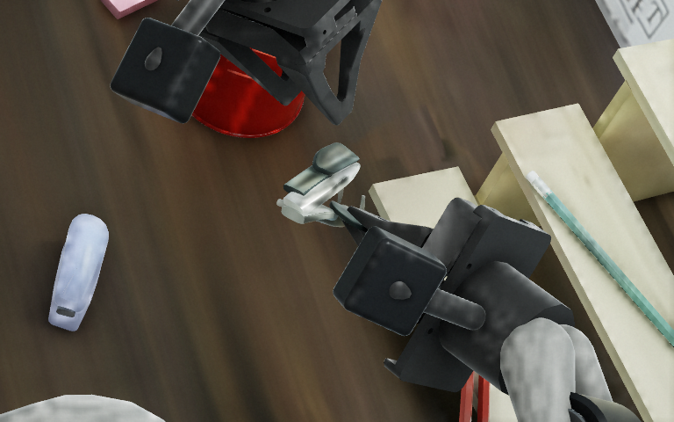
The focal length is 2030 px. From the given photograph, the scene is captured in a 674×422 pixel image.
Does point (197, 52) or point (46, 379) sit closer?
point (197, 52)

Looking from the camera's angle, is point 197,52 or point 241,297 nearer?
point 197,52

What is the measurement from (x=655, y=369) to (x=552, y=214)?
123 millimetres

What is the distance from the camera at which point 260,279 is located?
138.4 cm

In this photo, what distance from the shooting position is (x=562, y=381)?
102.2cm

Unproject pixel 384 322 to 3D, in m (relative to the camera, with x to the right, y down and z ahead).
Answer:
(0.024, 0.055, 1.014)

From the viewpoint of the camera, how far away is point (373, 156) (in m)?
1.471

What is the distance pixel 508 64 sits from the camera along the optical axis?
5.110 ft

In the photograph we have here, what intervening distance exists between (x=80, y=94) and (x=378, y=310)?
48.4 cm

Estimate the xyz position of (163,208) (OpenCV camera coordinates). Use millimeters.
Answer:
(-119, -2, 1395)

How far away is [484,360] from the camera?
1.055m

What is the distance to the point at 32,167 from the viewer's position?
1384mm

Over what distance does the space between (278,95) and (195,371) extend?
27.0cm

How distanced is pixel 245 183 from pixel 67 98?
0.455 ft

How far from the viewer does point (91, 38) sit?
146.1 cm

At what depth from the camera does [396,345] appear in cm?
138.4

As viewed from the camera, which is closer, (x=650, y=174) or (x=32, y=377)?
(x=32, y=377)
